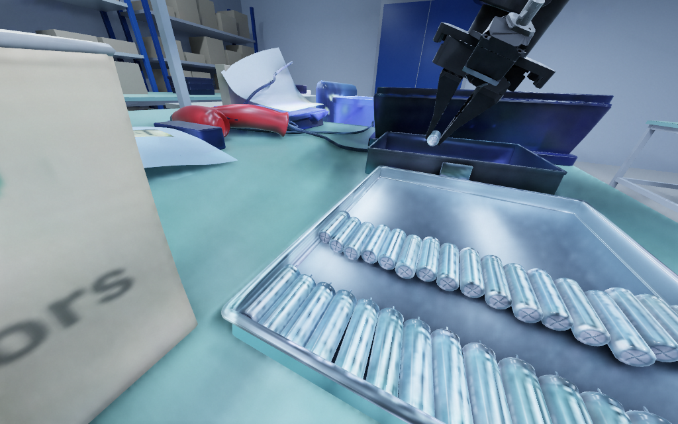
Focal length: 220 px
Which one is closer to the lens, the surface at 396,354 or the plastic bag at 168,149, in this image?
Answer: surface at 396,354
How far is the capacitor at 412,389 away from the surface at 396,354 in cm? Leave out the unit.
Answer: 1.4
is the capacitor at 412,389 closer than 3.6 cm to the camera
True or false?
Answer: false
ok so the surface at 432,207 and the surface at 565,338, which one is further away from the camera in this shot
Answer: surface at 432,207
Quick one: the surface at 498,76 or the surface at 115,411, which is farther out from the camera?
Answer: surface at 498,76
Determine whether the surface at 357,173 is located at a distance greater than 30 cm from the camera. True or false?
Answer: true
